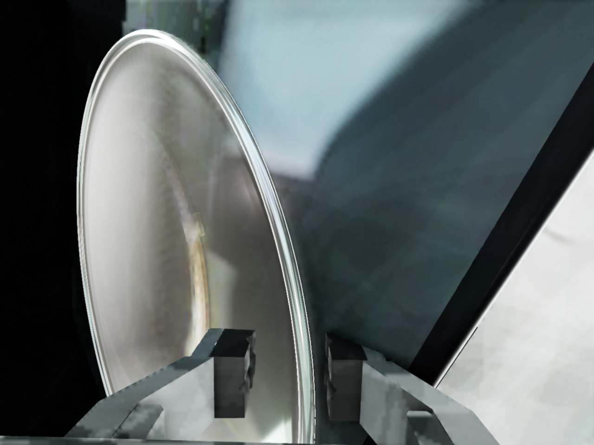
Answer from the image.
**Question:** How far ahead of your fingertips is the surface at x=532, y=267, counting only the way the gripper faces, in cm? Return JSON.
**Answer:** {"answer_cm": 1.0}

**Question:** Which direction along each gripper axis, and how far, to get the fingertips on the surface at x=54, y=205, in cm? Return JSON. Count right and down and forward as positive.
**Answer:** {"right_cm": -30.8, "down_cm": -4.0, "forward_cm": 23.9}

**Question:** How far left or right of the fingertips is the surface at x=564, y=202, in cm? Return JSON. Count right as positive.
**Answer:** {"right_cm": 9.4}

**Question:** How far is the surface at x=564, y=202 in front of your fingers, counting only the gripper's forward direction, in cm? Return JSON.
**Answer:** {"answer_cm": 0.6}

